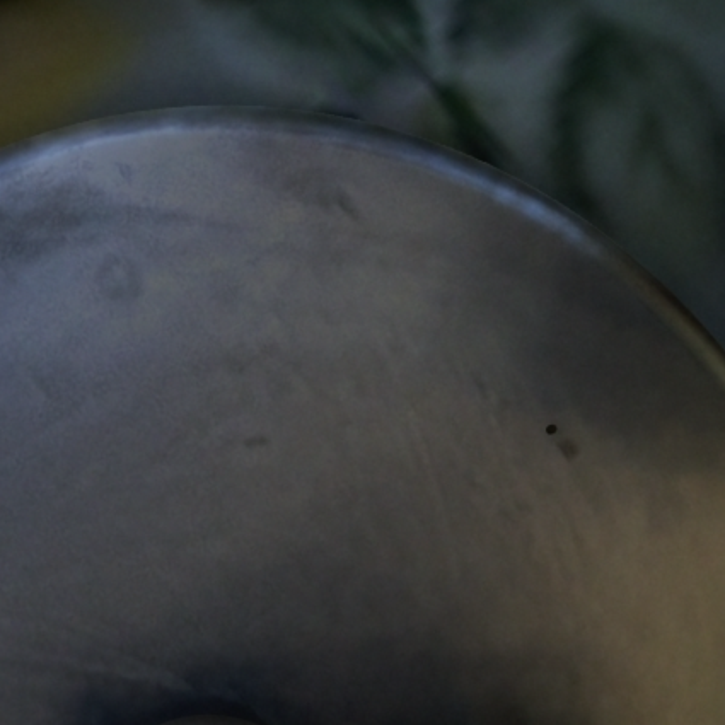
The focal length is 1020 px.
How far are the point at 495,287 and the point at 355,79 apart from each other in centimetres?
4.2

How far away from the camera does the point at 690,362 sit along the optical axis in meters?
0.125

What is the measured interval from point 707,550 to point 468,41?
7.5 cm

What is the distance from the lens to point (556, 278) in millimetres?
124

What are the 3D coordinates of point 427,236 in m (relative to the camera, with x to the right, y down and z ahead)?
(0.008, -0.015, 0.124)

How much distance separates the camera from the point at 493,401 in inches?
4.84

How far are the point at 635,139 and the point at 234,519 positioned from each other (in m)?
0.079

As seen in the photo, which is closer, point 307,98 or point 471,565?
point 471,565

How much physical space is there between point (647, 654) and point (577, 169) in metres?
0.065

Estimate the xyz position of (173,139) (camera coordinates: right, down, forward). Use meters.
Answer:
(-0.023, -0.028, 0.124)

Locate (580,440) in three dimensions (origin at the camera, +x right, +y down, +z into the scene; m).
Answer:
(0.025, 0.009, 0.123)

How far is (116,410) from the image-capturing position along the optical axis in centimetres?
12.1

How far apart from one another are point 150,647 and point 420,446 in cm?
3.9

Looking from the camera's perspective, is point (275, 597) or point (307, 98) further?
point (307, 98)

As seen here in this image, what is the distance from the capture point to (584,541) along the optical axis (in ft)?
0.403

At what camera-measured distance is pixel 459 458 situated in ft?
0.401

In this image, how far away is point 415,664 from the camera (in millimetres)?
121

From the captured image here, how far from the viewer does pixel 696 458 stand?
0.125 meters

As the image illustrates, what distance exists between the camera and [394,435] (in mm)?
122

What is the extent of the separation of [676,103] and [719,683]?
7.8cm
